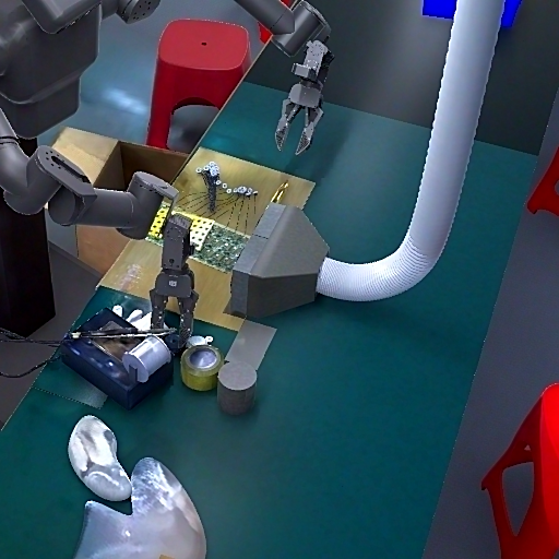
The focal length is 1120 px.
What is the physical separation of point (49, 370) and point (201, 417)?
13.35 inches

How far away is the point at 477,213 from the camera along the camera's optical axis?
110.59 inches

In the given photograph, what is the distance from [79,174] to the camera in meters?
2.11

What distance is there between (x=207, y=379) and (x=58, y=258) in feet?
3.71

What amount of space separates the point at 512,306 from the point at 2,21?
203.3 centimetres

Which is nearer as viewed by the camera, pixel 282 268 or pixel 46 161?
pixel 46 161

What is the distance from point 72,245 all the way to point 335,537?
1.90 metres

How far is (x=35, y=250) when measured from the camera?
289.9 centimetres

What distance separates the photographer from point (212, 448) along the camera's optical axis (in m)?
2.23

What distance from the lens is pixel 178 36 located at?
3845 millimetres

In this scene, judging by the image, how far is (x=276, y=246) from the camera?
2477mm

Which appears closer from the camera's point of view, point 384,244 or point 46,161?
point 46,161

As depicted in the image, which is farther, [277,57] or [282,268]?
[277,57]

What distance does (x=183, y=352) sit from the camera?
7.692ft

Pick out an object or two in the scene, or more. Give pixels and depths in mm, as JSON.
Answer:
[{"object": "green circuit board panel", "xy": [217, 236], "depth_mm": 2676}, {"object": "fume extractor", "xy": [276, 259], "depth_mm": 2449}]

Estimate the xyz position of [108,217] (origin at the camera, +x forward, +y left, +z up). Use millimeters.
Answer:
(2202, 336, 121)

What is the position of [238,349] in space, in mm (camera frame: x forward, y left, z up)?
(2424, 89, -152)

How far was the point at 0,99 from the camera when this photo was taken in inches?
94.66
